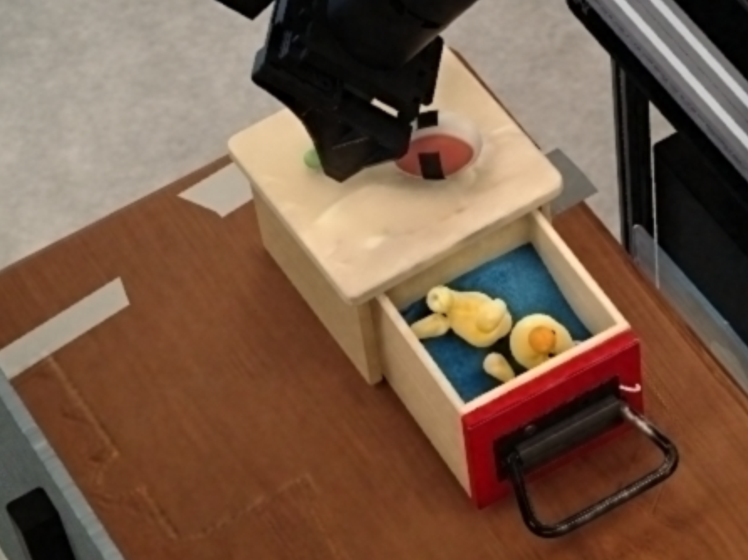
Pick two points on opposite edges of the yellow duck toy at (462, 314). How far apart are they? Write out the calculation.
True size ≈ 2.7 cm
Edges: (459, 336), (466, 291)
Size in the image = √((466 − 459)² + (336 − 291)²) = 46 px
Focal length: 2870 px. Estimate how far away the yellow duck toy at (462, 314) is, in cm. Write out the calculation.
Distance from the camera = focal length × true size ÷ size in the image = 2870 × 2.7 ÷ 46 = 168.5 cm
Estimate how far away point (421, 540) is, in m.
1.669
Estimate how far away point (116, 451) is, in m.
1.723
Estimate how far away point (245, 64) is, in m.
2.787
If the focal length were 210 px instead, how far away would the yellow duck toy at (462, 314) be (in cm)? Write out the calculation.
Distance from the camera = focal length × true size ÷ size in the image = 210 × 2.7 ÷ 46 = 12.3 cm
